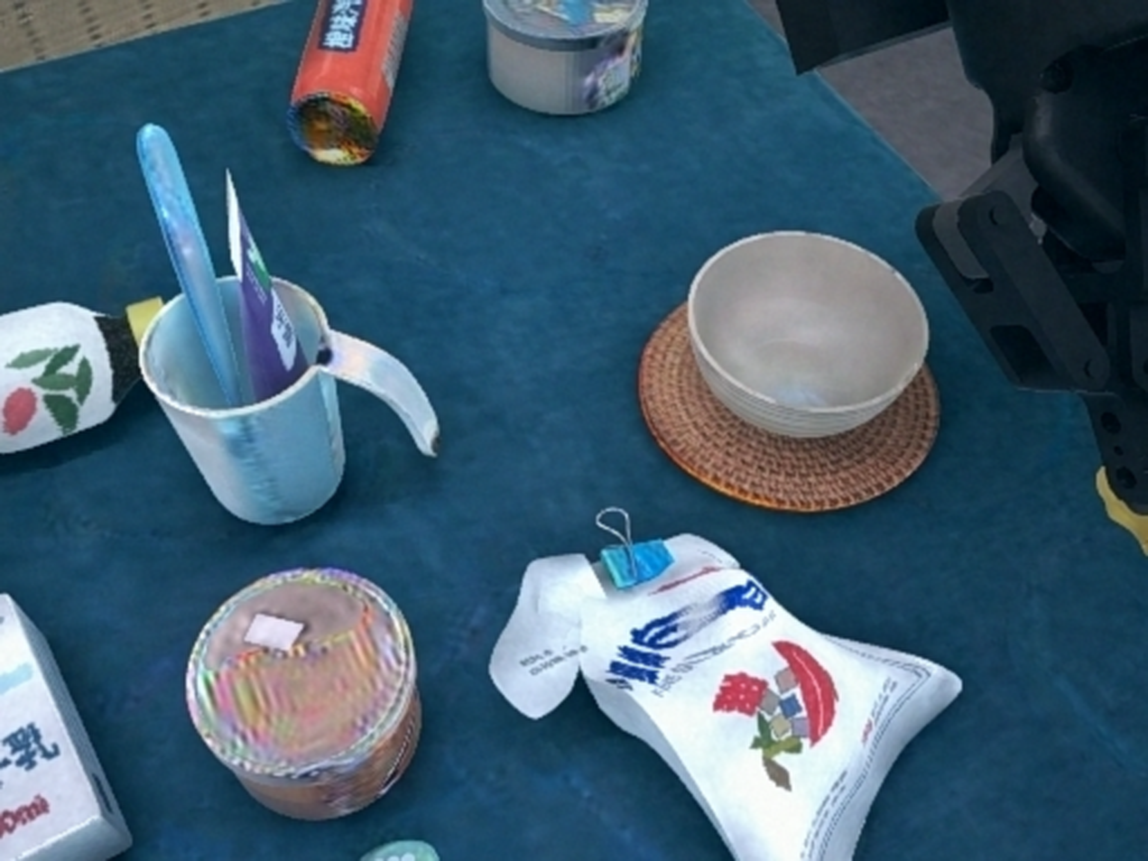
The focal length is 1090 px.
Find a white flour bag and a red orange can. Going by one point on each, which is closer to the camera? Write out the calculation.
White flour bag: pixel (716, 667), depth ≈ 43.1 cm
Red orange can: pixel (337, 59), depth ≈ 65.0 cm
Comparison: 43.1 < 65.0
Closer: white flour bag
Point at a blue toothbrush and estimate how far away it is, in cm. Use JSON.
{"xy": [207, 292], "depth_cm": 47.3}
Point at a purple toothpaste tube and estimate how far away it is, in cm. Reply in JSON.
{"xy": [270, 355], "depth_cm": 45.7}
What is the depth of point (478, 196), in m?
0.667
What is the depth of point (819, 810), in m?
0.423
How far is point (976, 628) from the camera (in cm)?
50.5
